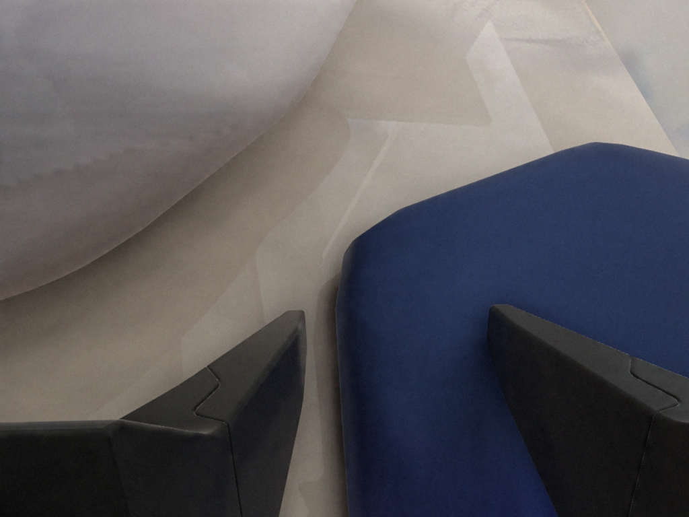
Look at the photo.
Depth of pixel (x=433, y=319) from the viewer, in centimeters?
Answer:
Estimated at 11.1 cm.
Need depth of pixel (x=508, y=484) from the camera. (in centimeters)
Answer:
Close to 9.8 cm.
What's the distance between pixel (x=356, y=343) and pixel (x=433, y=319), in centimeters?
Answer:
Around 2.0 cm.
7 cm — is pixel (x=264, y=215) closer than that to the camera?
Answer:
No.
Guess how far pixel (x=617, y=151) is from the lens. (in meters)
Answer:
Pixel (x=617, y=151) sits about 0.166 m away.
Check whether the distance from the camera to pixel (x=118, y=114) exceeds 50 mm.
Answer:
Yes.
